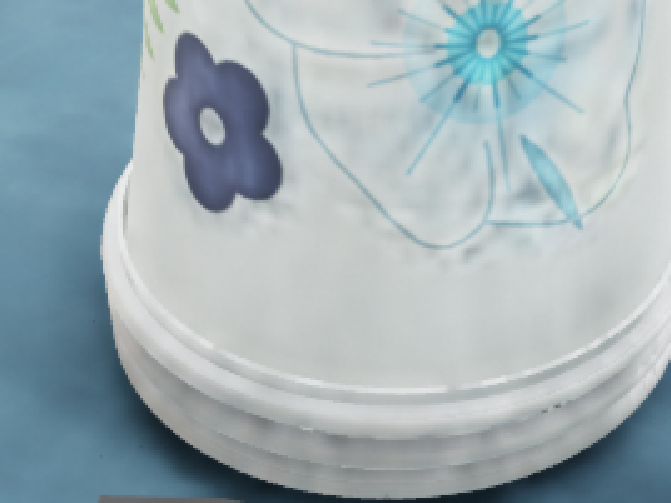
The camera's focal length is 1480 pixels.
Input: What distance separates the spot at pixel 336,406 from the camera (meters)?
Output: About 0.156 meters
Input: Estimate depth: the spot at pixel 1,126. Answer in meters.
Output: About 0.216 meters
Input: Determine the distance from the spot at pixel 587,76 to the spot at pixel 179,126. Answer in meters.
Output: About 0.042 meters
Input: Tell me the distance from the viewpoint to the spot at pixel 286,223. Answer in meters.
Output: About 0.148 meters
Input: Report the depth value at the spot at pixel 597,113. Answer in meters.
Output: About 0.144 meters
